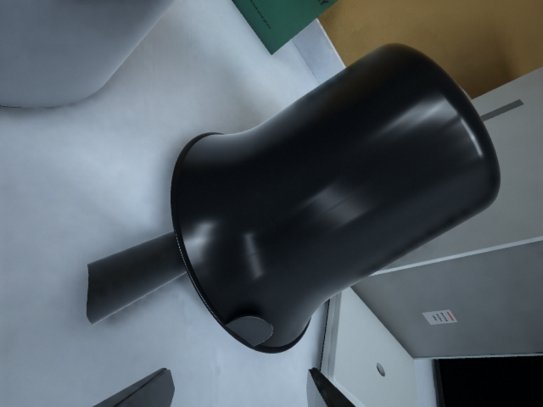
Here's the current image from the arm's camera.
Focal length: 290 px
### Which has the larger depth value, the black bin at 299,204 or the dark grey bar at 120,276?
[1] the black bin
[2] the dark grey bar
[1] the black bin

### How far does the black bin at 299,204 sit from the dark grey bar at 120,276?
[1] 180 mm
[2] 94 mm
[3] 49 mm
[2] 94 mm

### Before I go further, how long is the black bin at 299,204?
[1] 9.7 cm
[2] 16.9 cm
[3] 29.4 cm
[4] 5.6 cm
[2] 16.9 cm

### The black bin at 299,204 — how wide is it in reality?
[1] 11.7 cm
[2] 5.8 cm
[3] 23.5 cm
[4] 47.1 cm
[1] 11.7 cm

